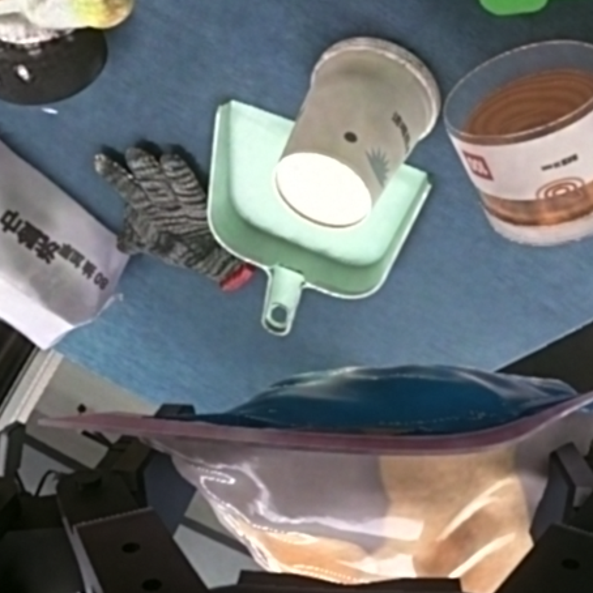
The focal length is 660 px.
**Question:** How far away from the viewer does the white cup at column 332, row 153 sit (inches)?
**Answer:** Roughly 11.5 inches.

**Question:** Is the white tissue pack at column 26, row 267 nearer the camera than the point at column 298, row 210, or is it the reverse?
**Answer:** Looks like the point at column 298, row 210.

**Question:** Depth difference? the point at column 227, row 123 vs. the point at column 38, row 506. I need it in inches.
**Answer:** Around 12.2 inches deeper.

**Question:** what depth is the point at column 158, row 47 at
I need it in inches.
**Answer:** I'd estimate 15.4 inches.

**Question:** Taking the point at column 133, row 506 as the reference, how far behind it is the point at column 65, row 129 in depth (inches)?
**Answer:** Roughly 15.5 inches.

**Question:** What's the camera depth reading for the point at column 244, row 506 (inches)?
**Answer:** I'd estimate 4.3 inches.

